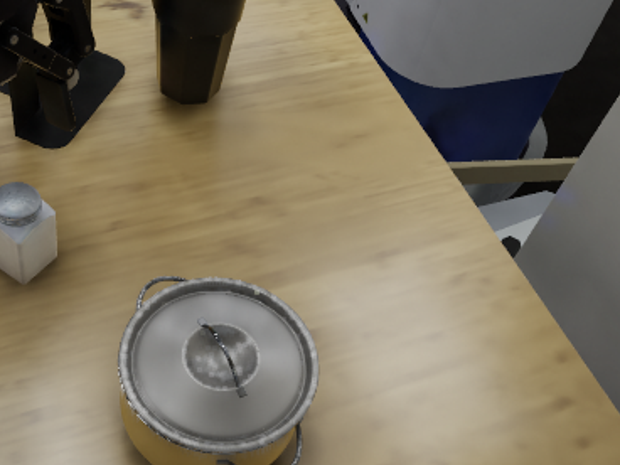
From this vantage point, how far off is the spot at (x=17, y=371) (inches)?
about 23.1 in
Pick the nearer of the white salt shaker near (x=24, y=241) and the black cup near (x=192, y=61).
the white salt shaker
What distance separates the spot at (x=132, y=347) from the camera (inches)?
about 21.7 in
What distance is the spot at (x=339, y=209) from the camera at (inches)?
about 28.6 in
